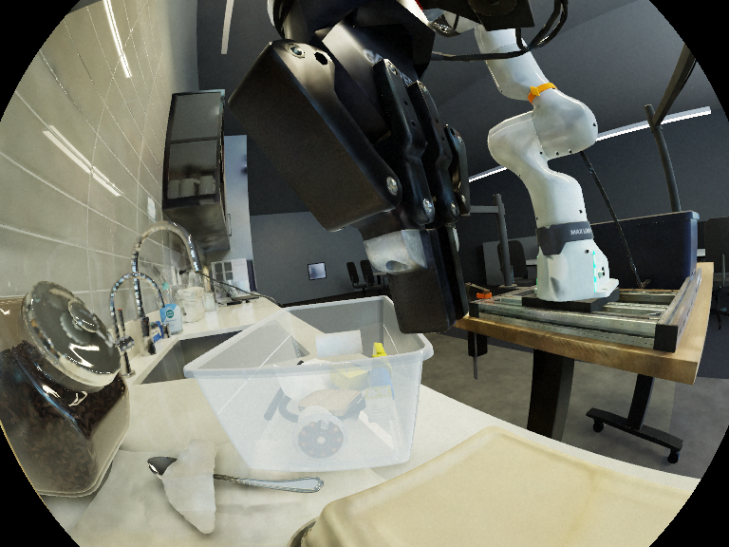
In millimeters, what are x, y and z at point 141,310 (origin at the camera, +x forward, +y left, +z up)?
(597, 643, -106)

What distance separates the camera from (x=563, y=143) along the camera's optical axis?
0.375 meters

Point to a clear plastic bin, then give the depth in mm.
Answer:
(289,431), 185 mm

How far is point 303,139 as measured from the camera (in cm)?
6.5

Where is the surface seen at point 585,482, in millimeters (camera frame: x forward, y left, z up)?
(64, -96, -91)

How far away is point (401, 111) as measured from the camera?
0.263ft

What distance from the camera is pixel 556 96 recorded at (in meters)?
0.345

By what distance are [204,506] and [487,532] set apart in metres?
0.204

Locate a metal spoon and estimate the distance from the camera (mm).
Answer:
(314, 486), 175 mm

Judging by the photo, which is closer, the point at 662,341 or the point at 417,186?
the point at 417,186

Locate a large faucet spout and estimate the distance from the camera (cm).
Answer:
[191, 242], 64.7 cm

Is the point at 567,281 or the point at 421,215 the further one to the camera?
the point at 567,281

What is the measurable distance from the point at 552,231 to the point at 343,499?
1.667ft

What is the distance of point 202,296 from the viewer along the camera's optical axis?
1338mm

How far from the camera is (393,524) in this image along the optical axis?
74 millimetres

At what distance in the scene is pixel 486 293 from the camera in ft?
2.116

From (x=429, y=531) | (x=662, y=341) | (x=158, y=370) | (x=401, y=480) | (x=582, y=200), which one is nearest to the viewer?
(x=429, y=531)

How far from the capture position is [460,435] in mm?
225

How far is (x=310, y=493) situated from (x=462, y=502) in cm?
14.8

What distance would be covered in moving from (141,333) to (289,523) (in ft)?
2.389
